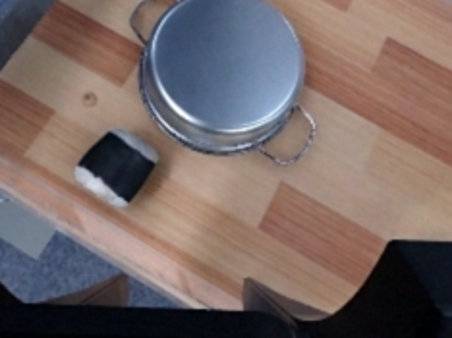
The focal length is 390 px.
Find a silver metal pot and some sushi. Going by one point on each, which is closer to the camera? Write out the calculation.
Silver metal pot: at (254, 70), depth ≈ 20.8 cm
Sushi: at (128, 155), depth ≈ 18.8 cm
Comparison: 18.8 < 20.8
Closer to the camera: sushi
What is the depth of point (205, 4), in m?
0.22
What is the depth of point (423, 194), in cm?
22.7
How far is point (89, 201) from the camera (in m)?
0.21
